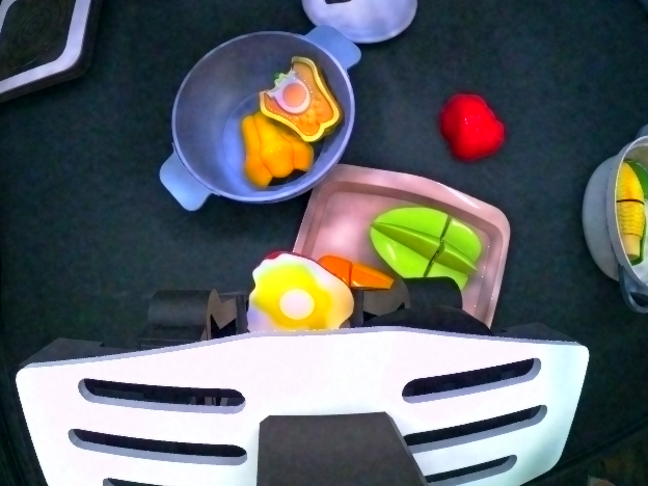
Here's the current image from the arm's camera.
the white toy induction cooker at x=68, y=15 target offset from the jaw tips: 22 cm to the left, 24 cm up, 12 cm forward
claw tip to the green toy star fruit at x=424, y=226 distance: 10 cm
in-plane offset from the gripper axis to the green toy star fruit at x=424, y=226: 8 cm to the right, 4 cm up
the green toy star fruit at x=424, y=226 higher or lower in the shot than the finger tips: higher
